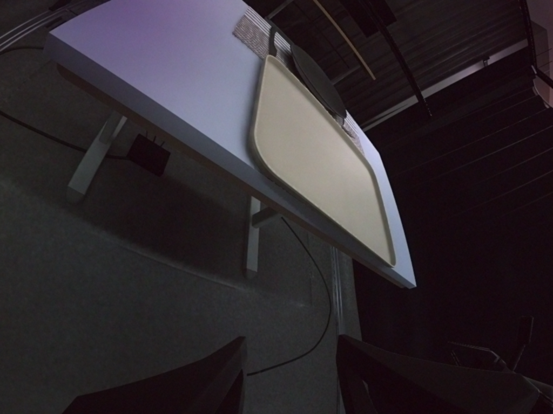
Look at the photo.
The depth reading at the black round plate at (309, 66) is 56.0 centimeters.
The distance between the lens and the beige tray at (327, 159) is 38.9 centimeters.
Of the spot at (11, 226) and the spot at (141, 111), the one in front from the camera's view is the spot at (141, 111).
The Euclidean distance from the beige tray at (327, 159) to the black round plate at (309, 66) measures 32.2 centimeters.
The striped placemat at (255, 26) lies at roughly 42.9 centimeters from the camera.
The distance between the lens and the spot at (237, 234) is 106.1 centimeters.
